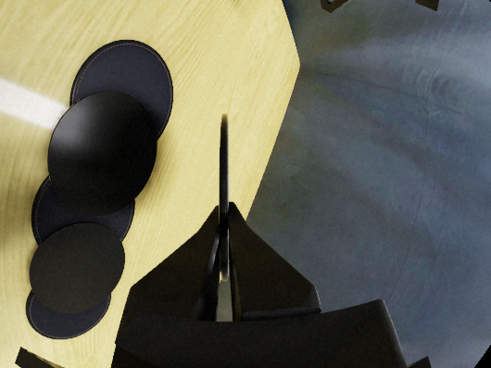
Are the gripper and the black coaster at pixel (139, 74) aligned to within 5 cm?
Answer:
nope
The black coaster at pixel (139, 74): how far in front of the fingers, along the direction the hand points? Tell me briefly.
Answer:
I'd say 10.3 cm.
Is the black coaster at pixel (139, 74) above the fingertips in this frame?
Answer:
Yep.
